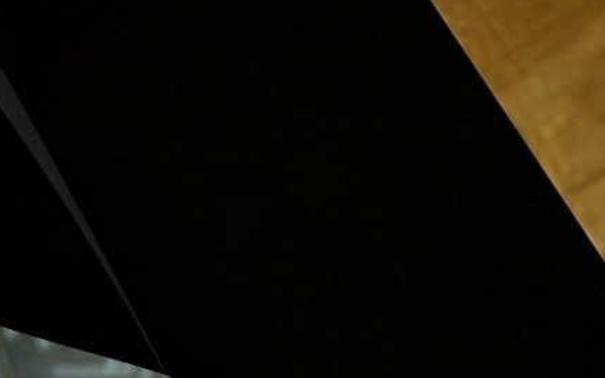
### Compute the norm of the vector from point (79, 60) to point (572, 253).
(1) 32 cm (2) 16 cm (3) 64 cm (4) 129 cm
1

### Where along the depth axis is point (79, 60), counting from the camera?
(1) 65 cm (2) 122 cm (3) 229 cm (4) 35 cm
3

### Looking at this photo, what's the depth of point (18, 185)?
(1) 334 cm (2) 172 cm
2

